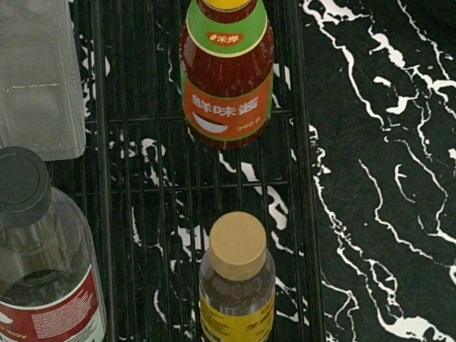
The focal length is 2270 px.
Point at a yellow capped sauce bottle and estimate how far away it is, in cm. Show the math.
Location: (238, 35)
Edge pixels: (180, 74), (272, 74)
Size in pixels = 272 - 180 = 92 px
True size ~ 5.1 cm
Depth = focal length * true size / size in pixels = 2270 * 5.1 / 92 = 125.8 cm
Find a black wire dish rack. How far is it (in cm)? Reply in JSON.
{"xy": [310, 248], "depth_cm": 128.6}
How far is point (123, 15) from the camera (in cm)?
151.4
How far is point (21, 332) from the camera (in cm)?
118.7
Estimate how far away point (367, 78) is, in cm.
150.3
